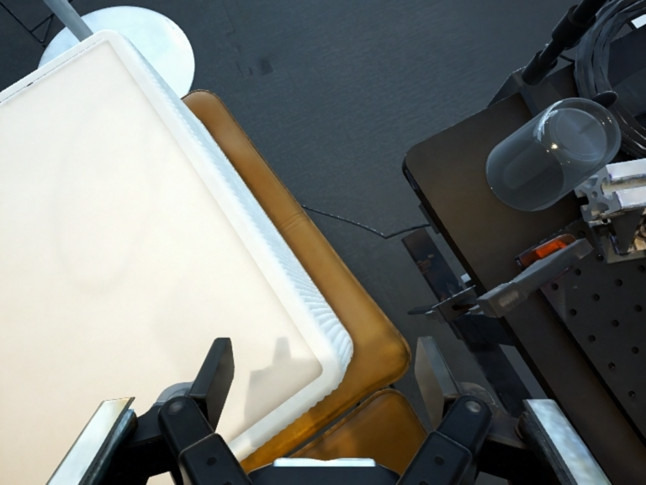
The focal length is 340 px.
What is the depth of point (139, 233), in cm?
25.8
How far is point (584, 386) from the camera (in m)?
0.29
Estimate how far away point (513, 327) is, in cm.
30.4
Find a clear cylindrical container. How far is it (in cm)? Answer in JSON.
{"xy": [542, 162], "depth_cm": 26.7}
